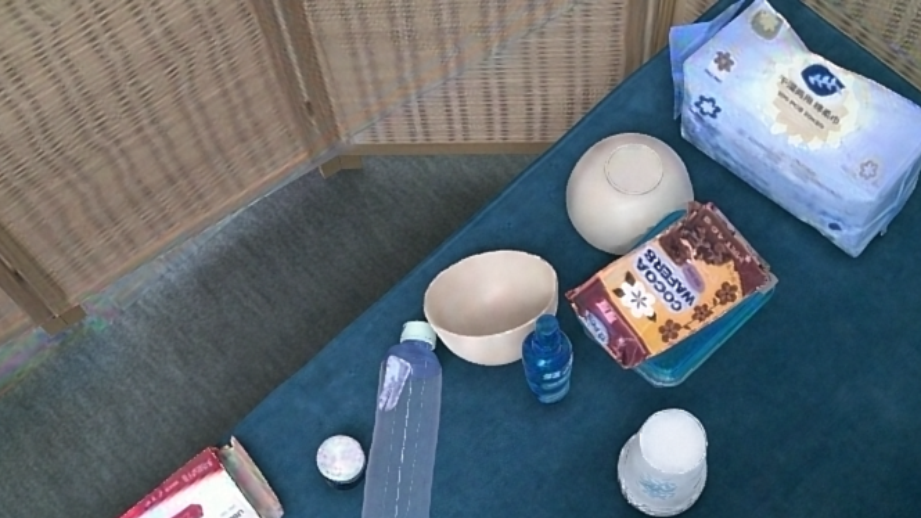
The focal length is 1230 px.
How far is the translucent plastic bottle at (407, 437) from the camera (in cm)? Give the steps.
Actual size ≈ 5.5 cm
Endpoints: (372, 434), (437, 440)
Size in pixels = √((437 − 372)² + (440 − 434)²) = 65 px
Depth = focal length × actual size / size in pixels = 1230 × 5.5 / 65 = 104.1 cm
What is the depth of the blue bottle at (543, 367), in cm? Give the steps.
Actual size ≈ 4.0 cm
Endpoints: (523, 367), (571, 367)
Size in pixels = 571 − 523 = 48 px
Depth = focal length × actual size / size in pixels = 1230 × 4.0 / 48 = 102.5 cm
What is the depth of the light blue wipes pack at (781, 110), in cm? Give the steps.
Actual size ≈ 25.8 cm
Endpoints: (669, 34), (908, 196)
Size in pixels = √((908 − 669)² + (196 − 34)²) = 289 px
Depth = focal length × actual size / size in pixels = 1230 × 25.8 / 289 = 109.8 cm
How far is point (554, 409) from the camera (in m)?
1.08
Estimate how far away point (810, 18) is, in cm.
120.6
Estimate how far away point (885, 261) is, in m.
1.11
